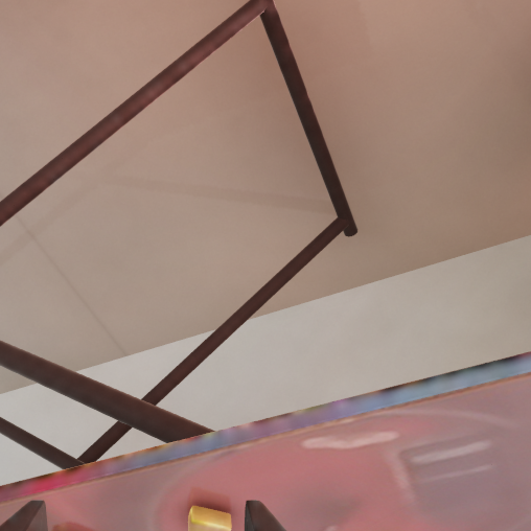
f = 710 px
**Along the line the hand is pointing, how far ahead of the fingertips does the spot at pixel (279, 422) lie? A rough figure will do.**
roughly 10 centimeters

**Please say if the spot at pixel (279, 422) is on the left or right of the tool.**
right

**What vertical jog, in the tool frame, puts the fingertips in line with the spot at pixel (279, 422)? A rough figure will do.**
down: 4 centimeters

